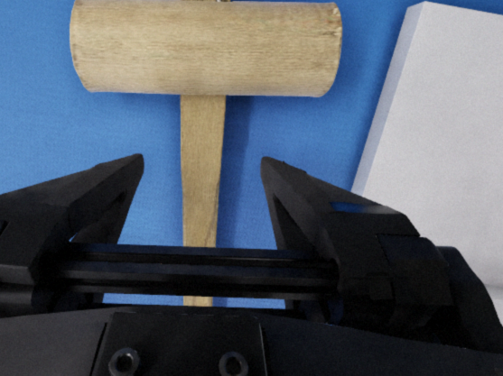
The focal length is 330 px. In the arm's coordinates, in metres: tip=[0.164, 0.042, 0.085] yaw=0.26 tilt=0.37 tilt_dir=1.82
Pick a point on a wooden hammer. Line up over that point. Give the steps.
Wooden hammer: at (194, 39)
Where the gripper would land: (202, 152)
Offset right in the picture ~ -0.006 m
Offset up in the picture ~ 0.053 m
Picture right, in the arm's axes = (cos(yaw), sin(yaw)) = (cos(0.26), sin(0.26)) = (0.966, 0.257)
Picture up, in the arm's axes = (-sin(yaw), cos(yaw)) = (-0.257, 0.966)
Move = offset right * picture right + offset up * picture up = -0.006 * (0.966, 0.257) + 0.053 * (-0.257, 0.966) = (-0.019, 0.050) m
Target = tip + move = (0.164, 0.042) + (-0.019, 0.050) = (0.145, 0.092) m
Length of the move = sqrt((-0.019)**2 + 0.050**2) = 0.053 m
Lined up before moving (within 0.02 m)? 0.053 >= 0.02, so no
